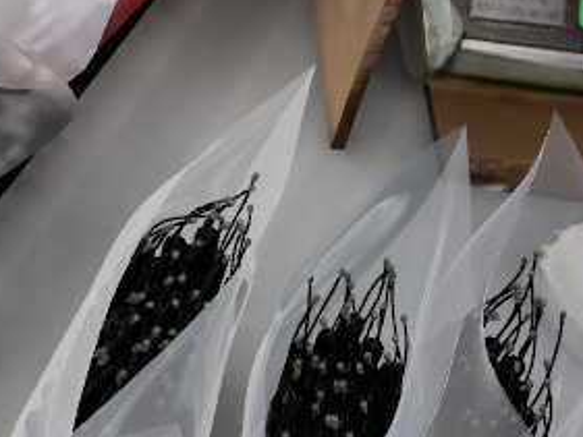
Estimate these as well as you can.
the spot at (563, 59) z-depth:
60.5 cm
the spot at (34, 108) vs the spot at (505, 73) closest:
the spot at (34, 108)
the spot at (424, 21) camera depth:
58.3 cm
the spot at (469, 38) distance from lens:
59.0 cm
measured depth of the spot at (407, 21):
60.7 cm
